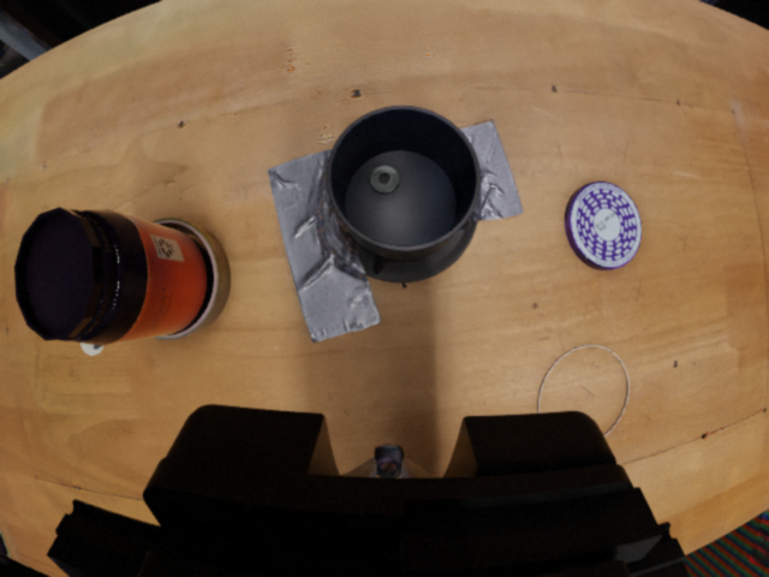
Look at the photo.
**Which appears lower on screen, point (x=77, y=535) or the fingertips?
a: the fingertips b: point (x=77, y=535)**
b

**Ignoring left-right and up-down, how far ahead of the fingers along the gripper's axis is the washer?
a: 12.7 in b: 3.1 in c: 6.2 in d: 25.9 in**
c

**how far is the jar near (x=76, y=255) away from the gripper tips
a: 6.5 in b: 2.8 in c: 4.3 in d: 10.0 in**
a

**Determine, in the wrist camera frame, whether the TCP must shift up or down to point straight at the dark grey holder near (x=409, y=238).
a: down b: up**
b

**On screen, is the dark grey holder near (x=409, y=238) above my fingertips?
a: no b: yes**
b

